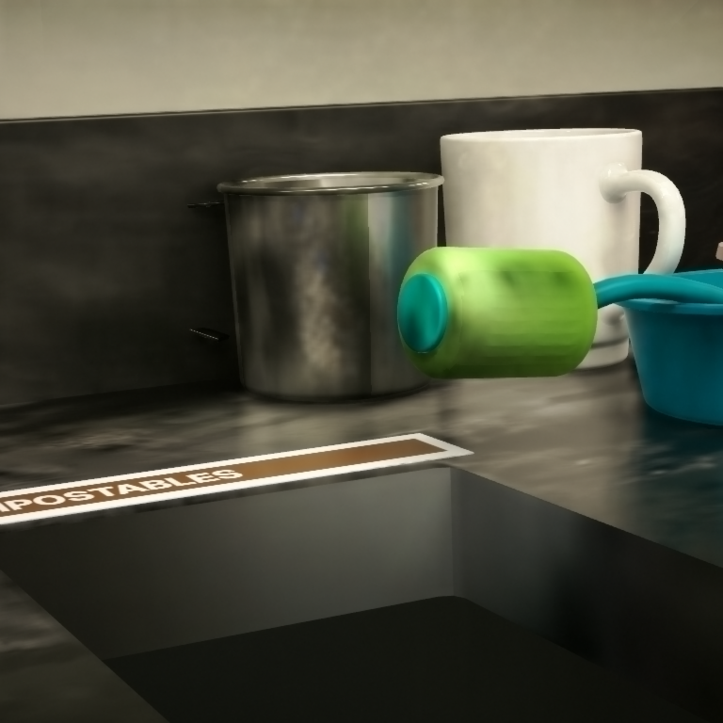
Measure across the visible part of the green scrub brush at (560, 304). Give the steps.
Physical size: about 3.8 cm
Opposite edges: (560, 250), (560, 375)
Size in the image = 375 - 250 = 125 px
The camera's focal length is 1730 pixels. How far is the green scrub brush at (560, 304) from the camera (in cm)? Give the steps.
Distance from the camera = focal length * physical size / size in the image = 1730 * 3.8 / 125 = 52.6 cm
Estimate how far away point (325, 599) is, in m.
0.509
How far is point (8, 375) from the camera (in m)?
0.643
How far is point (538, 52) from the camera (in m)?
0.745
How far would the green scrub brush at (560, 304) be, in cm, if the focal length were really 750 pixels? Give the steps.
Distance from the camera = focal length * physical size / size in the image = 750 * 3.8 / 125 = 22.8 cm
